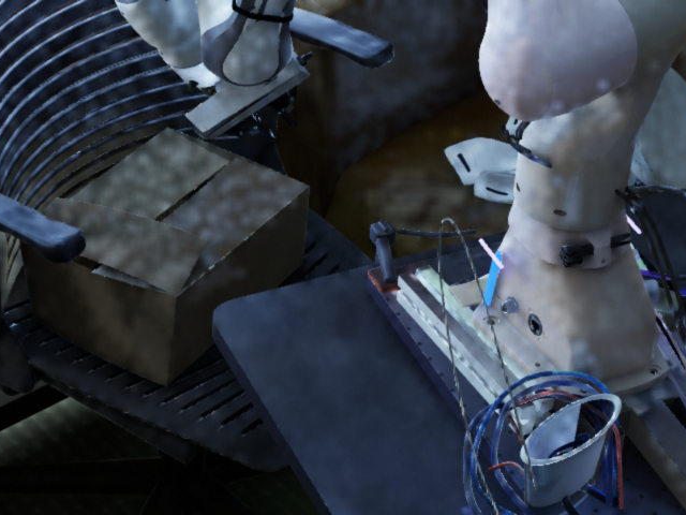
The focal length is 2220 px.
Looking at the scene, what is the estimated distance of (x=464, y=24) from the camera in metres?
3.16

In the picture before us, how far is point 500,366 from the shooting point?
7.349 ft

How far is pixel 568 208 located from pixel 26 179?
2.728 feet

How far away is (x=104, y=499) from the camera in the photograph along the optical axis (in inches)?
124.73

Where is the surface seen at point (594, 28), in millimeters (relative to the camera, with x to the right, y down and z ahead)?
(230, -209, 2027)

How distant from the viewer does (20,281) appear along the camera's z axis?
2.83 meters

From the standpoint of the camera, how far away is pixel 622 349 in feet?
7.19

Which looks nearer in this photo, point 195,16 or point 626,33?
point 626,33

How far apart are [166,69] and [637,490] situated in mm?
993

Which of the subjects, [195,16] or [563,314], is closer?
[563,314]

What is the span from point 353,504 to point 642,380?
317mm

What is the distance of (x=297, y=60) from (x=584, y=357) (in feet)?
1.87

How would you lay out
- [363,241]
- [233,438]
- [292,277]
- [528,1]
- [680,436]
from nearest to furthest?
[528,1], [680,436], [233,438], [292,277], [363,241]

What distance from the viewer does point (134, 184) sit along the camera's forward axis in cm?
278.4

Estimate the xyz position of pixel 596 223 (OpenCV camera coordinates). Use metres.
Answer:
(0.249, -0.033, 2.176)

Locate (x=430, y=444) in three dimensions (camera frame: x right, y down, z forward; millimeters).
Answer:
(87, 186, 2213)

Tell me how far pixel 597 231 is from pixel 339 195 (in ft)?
3.17

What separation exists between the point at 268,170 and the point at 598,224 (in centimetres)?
73.6

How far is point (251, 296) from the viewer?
2377mm

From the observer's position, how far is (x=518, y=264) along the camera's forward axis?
2219 mm

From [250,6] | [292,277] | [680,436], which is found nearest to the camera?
[680,436]

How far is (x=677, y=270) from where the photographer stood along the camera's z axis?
2449mm
